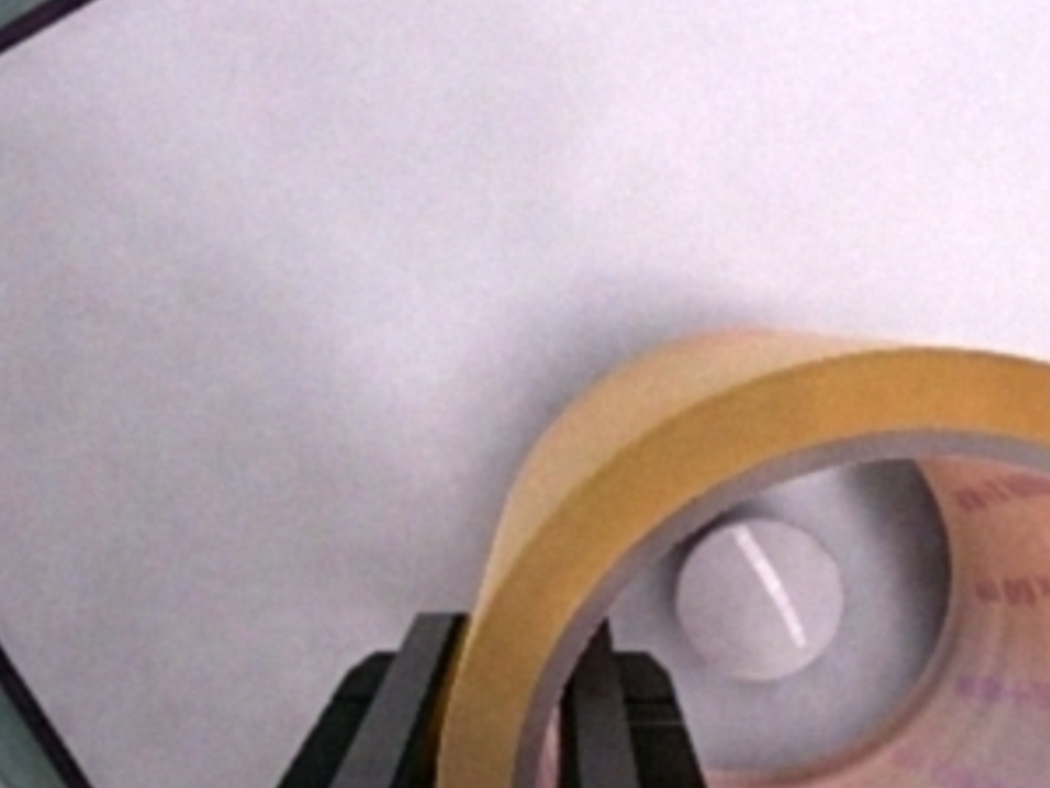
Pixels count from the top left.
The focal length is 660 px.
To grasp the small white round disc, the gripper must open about 0.029 metres.
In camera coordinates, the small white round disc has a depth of 0.111 metres.
